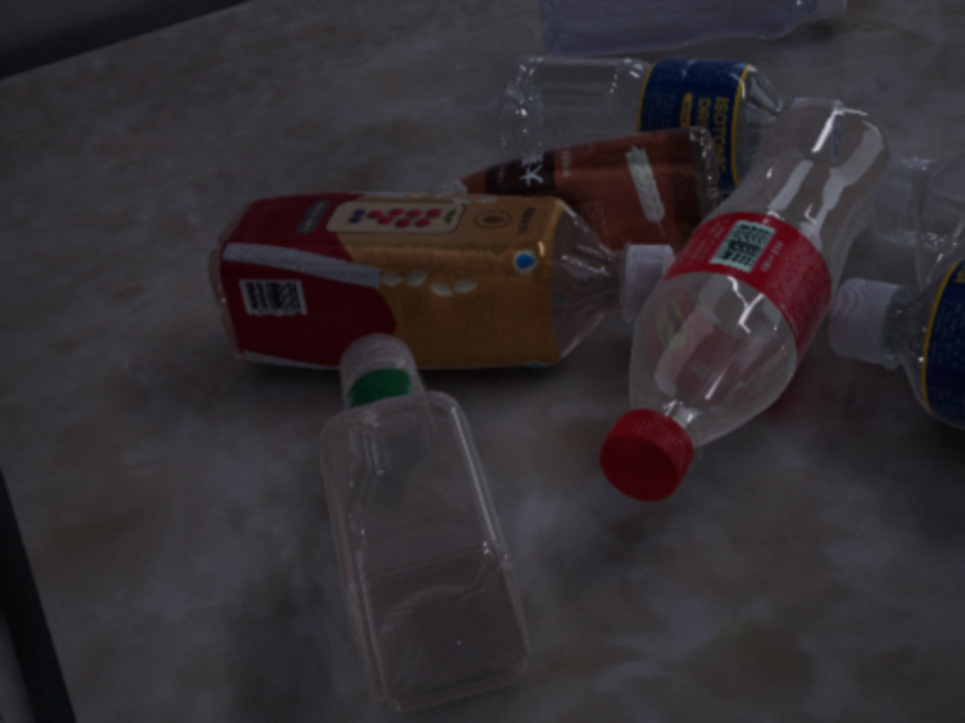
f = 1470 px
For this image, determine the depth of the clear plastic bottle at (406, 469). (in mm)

roughly 481 millimeters

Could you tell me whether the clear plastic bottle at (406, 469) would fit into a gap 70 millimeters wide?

yes

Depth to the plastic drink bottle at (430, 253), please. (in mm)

roughly 590 millimeters

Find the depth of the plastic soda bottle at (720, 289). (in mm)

roughly 531 millimeters

